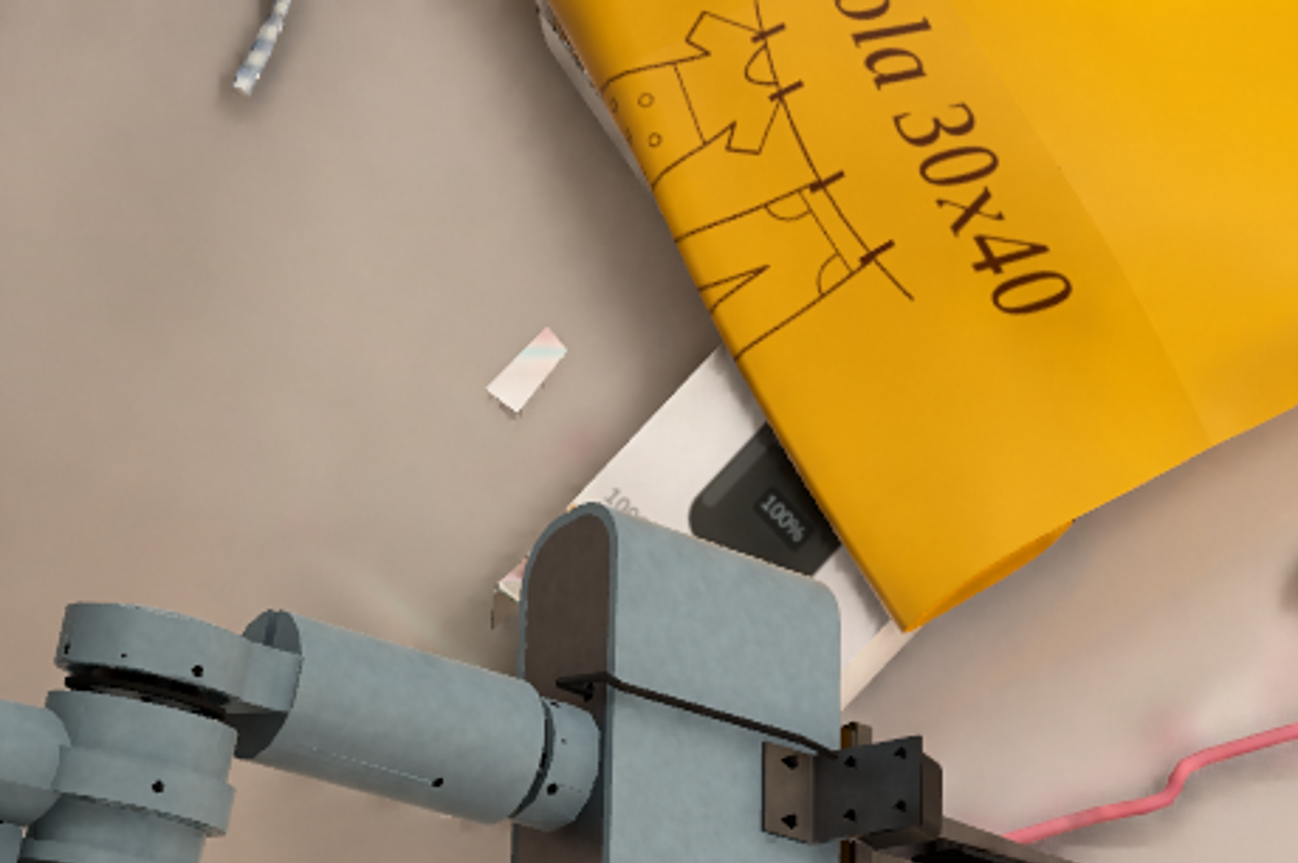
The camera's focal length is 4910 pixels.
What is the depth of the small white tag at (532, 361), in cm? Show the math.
Physical span ≈ 2.7 cm
Edge pixels: (502, 399), (554, 335)
Span in pixels = √((554 - 502)² + (399 - 335)²) = 82 px
Distance from the camera = focal length × physical span / span in pixels = 4910 × 2.7 / 82 = 161.7 cm
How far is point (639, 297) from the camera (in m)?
1.585
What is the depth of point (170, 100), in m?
1.617
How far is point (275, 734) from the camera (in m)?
1.309
